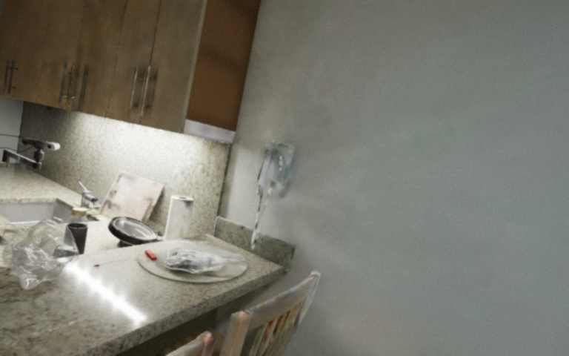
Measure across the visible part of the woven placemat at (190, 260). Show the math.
Real size: about 41.5 cm
Edge pixels: (137, 258), (247, 264)
Size in the image = sqrt((247 - 137)^2 + (264 - 258)^2) = 110 px
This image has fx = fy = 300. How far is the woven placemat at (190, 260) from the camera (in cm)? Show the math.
Depth = focal length * real size / size in the image = 300 * 41.5 / 110 = 113.2 cm
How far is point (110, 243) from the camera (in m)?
1.484
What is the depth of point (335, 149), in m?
1.240
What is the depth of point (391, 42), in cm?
114.0
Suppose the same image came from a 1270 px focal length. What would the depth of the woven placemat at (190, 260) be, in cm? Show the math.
Depth = focal length * real size / size in the image = 1270 * 41.5 / 110 = 479.1 cm
